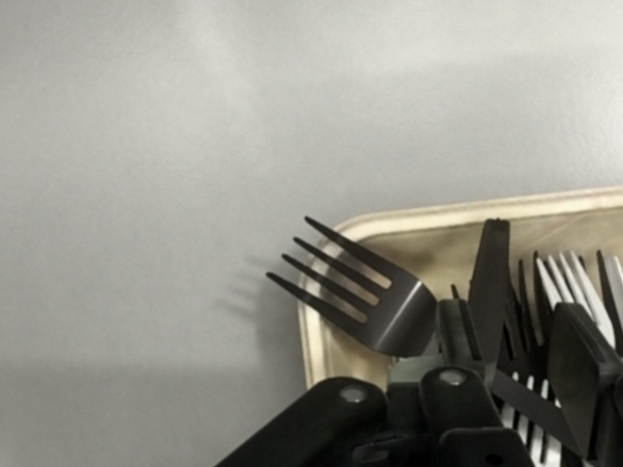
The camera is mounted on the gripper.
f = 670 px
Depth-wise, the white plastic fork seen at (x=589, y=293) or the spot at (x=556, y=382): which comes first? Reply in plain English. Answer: The spot at (x=556, y=382), by the look of it.
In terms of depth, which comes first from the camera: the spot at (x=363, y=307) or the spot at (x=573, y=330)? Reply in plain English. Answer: Pretty sure it's the spot at (x=573, y=330).
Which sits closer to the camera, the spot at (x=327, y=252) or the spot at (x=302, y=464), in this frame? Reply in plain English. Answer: The spot at (x=302, y=464) is nearer.
